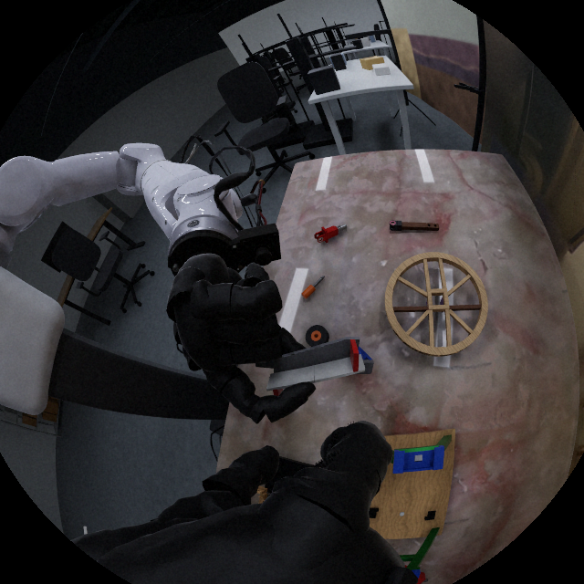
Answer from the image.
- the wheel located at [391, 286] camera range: 34.8 cm.
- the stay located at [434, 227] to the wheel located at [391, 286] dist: 17.6 cm.
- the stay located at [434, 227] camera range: 38.5 cm.
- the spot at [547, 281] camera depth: 24.1 cm.
